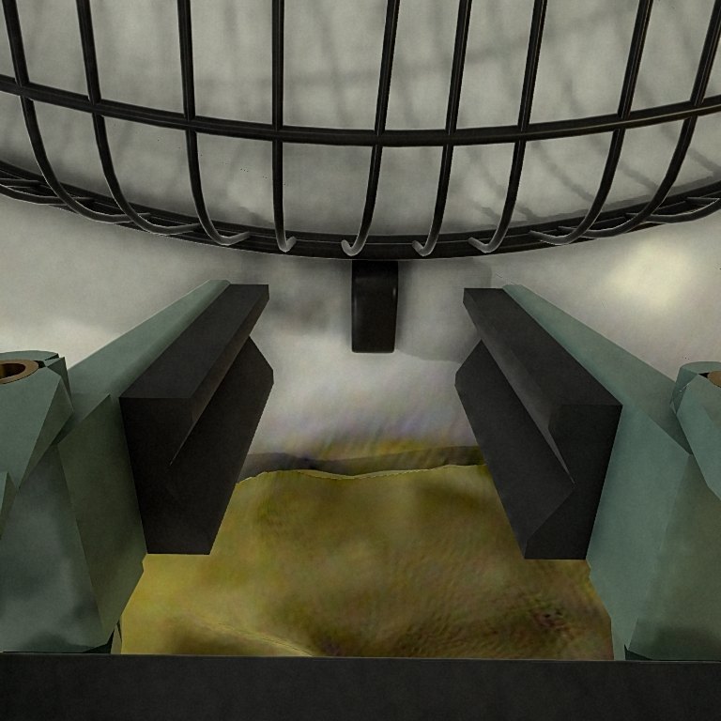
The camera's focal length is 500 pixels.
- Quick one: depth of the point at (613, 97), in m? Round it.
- About 0.09 metres
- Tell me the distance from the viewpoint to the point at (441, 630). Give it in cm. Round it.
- About 12 centimetres
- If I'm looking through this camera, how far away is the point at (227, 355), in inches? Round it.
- About 3 inches
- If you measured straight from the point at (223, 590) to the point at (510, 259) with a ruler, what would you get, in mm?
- About 96 millimetres
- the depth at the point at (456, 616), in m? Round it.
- About 0.12 metres
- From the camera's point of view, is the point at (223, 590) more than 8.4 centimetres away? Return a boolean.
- True
